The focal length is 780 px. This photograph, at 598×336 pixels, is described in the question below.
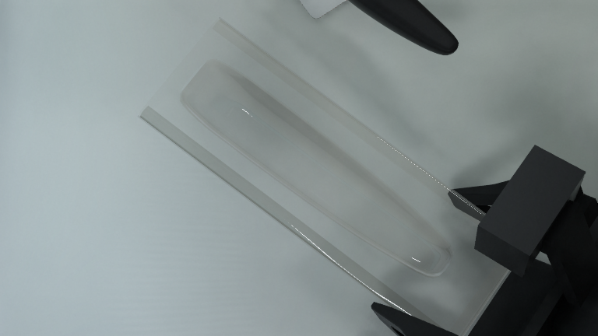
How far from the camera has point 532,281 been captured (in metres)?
0.35

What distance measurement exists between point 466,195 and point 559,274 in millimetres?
120

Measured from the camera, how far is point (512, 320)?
1.142 ft

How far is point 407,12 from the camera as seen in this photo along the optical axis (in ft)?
1.35

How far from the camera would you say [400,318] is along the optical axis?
391 mm

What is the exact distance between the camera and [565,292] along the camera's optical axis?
321mm

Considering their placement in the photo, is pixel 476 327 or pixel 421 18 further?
pixel 421 18

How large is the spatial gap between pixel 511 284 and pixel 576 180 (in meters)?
0.08

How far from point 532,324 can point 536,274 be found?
0.03 metres

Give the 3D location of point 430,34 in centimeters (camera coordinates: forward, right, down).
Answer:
(40.5, 6.8, -7.0)

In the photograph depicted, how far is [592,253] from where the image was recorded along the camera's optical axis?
0.32 meters

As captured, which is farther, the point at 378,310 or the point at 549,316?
the point at 378,310

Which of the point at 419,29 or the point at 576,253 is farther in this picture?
the point at 419,29

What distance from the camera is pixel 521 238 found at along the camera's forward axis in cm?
29.1

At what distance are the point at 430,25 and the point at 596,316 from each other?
0.550 ft

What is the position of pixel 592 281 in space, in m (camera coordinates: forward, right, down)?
(0.324, 0.122, 0.047)

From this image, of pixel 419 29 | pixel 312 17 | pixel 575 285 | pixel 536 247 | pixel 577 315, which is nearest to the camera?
pixel 536 247

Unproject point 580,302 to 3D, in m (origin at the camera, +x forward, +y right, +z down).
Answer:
(0.322, 0.117, 0.056)

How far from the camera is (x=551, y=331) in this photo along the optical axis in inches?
13.52

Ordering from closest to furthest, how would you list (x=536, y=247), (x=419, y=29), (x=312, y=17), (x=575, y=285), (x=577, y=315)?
(x=536, y=247) → (x=575, y=285) → (x=577, y=315) → (x=419, y=29) → (x=312, y=17)

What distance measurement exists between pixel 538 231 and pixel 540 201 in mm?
13

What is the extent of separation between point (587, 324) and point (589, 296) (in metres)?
0.01

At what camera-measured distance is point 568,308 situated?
341mm
